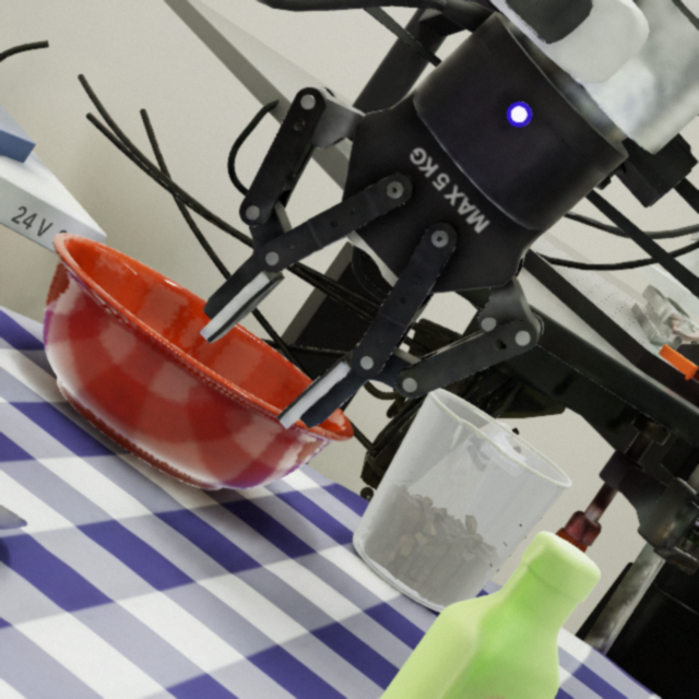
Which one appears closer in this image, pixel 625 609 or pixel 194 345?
pixel 194 345

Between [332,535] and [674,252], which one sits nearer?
[332,535]

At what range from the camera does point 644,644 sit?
4.376 ft

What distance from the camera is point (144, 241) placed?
2318 millimetres

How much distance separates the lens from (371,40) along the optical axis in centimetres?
233.1

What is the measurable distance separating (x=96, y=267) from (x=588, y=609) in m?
1.866

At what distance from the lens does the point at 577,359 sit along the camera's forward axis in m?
1.183

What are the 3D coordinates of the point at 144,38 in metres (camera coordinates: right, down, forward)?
(-0.209, -0.317, 2.220)

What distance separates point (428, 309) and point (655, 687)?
1195mm

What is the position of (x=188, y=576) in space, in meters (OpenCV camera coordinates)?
(-0.063, 0.088, 0.845)

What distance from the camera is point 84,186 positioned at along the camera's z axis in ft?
7.421

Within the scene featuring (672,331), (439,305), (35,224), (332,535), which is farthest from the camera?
(439,305)

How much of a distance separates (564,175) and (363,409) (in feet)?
5.675

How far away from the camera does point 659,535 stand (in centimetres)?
120.5

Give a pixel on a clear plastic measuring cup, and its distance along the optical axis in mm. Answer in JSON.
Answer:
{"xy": [465, 501], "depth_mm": 1027}

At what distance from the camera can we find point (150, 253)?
7.635 ft

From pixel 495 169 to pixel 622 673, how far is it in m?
0.472

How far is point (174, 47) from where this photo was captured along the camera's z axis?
223.8cm
